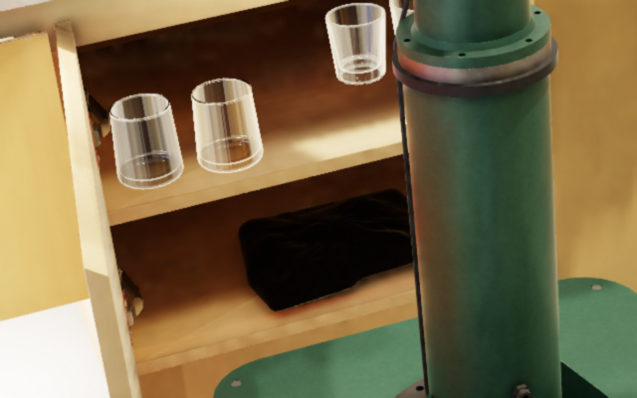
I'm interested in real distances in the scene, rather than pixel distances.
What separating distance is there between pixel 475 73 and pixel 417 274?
0.903ft

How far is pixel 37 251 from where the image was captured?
179.7 cm

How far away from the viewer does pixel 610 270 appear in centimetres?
206.6

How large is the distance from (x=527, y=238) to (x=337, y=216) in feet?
2.215

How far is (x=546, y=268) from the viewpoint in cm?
148.8

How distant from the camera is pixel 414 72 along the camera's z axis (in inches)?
54.92

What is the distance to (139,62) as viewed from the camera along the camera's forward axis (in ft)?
7.240

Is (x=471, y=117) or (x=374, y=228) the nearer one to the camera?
(x=471, y=117)

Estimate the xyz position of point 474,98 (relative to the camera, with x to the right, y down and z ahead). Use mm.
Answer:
(132, -86, 1379)

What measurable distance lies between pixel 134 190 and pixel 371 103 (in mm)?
330

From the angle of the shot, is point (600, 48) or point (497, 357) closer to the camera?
point (497, 357)

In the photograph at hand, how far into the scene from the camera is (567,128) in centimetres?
195.2

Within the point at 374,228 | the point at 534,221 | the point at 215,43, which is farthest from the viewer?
the point at 215,43

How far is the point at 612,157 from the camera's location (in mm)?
1991

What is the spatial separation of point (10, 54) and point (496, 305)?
1.911ft

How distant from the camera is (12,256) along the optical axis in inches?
70.46

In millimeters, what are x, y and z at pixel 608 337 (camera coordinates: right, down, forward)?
(317, 152, 1769)
